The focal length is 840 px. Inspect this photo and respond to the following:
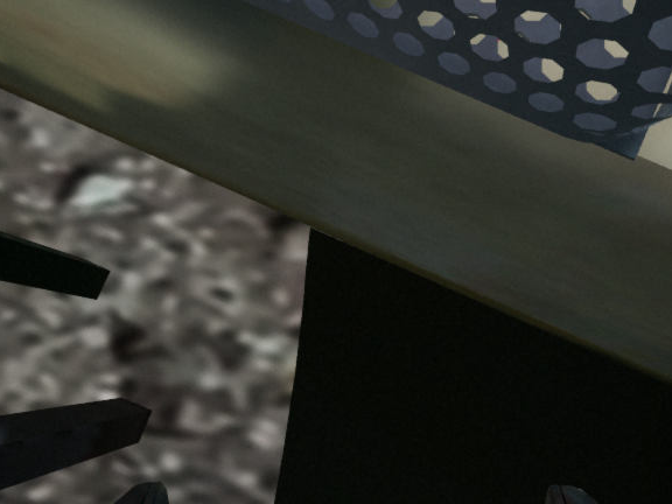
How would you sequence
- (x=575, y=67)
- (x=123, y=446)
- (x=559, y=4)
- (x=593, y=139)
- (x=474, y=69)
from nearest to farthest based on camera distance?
(x=559, y=4) < (x=575, y=67) < (x=474, y=69) < (x=593, y=139) < (x=123, y=446)

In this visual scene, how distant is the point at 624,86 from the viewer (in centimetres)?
24.1

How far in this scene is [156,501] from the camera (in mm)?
92

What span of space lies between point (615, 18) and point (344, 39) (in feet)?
0.356

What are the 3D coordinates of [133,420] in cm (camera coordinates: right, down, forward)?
(-23.3, 19.4, 96.9)

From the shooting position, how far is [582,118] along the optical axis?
32.6 cm

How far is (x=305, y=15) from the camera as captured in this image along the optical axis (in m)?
0.322

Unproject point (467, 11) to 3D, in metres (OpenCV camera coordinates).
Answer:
(0.053, -0.097, 0.334)

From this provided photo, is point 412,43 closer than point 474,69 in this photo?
No

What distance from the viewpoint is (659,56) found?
8.19 inches

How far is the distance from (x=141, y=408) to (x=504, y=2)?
0.884m

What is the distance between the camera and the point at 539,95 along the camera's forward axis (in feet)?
1.077

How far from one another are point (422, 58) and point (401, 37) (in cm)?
3.0

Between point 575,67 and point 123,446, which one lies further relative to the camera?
point 123,446

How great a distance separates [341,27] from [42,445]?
53.0cm

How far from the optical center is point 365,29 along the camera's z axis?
0.335 m

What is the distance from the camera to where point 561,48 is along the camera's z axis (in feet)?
0.765

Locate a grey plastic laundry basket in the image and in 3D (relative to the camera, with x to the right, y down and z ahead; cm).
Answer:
(643,75), at (12.2, -7.0, 32.7)
